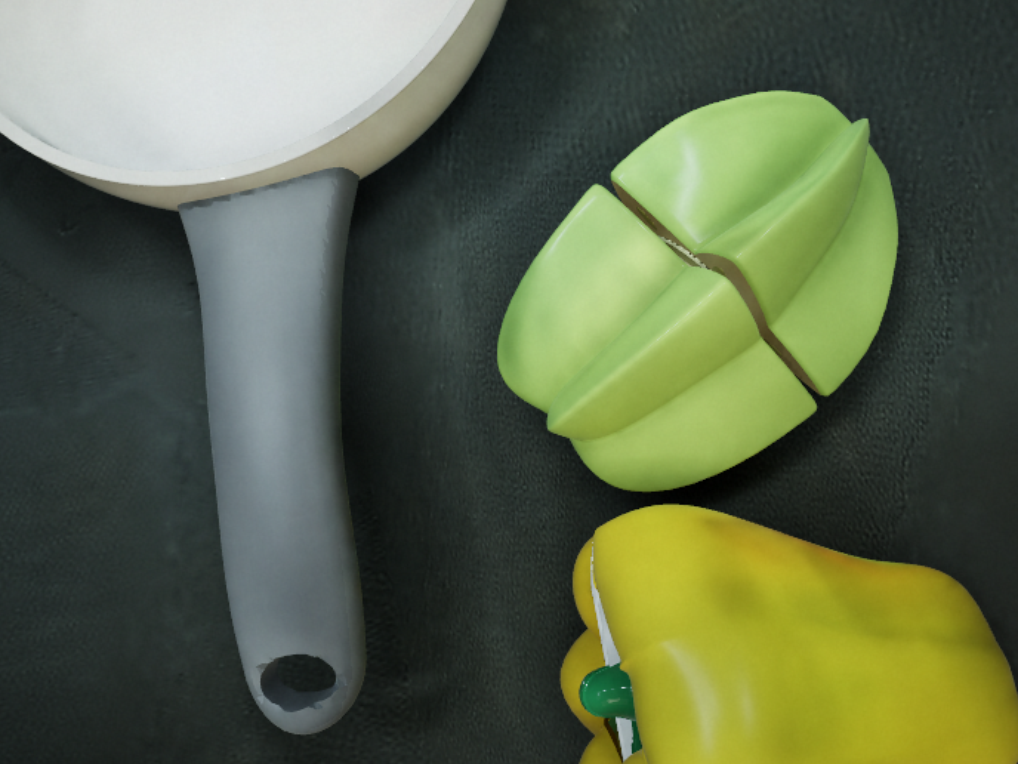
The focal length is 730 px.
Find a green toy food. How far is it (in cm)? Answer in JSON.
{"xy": [605, 378], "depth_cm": 10.2}
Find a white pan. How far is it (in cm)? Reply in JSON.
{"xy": [196, 57], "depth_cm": 16.2}
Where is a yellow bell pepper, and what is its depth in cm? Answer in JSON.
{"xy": [585, 658], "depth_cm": 12.0}
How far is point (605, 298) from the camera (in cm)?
11.2
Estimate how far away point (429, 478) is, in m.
0.14
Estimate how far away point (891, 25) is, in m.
0.14
